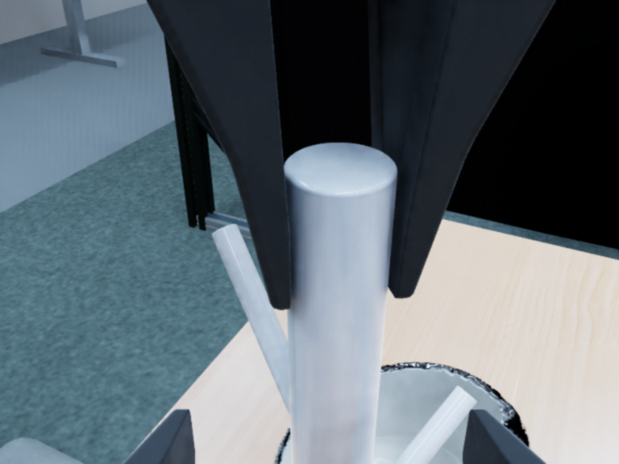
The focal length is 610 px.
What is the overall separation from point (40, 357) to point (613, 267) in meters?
1.184

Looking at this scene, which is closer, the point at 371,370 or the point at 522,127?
the point at 371,370

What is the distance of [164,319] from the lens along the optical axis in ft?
4.718

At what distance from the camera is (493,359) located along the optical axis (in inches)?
18.56

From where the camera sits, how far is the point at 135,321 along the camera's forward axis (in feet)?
4.705

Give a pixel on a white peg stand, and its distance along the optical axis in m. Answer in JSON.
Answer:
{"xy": [310, 368], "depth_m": 0.122}

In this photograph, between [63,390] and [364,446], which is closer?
[364,446]

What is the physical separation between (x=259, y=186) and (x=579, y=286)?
1.718ft

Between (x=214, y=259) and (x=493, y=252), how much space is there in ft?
3.747

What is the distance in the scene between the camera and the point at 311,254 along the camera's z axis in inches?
4.22

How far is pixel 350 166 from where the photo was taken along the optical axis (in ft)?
0.350

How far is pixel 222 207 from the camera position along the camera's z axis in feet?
6.216

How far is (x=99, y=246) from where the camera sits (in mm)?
1712

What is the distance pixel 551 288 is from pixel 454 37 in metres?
0.510

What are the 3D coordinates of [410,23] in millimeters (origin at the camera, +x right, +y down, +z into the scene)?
(20, -42, 123)

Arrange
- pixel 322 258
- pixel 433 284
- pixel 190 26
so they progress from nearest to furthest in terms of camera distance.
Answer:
pixel 190 26, pixel 322 258, pixel 433 284

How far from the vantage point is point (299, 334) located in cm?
12.0

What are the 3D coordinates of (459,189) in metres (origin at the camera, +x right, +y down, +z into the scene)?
(0.447, -0.126, 1.815)
